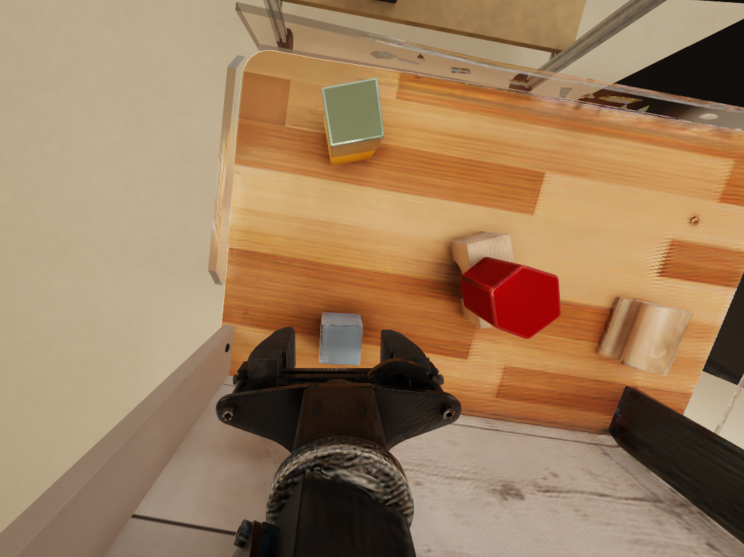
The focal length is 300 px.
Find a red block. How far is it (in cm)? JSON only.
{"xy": [507, 291], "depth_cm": 16.4}
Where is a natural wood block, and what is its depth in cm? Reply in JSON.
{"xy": [659, 337], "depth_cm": 21.3}
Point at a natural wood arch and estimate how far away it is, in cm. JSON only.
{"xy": [460, 254], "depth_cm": 21.4}
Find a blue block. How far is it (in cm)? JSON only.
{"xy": [338, 343], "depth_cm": 21.3}
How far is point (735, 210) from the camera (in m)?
0.23
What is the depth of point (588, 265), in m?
0.23
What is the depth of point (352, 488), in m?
0.08
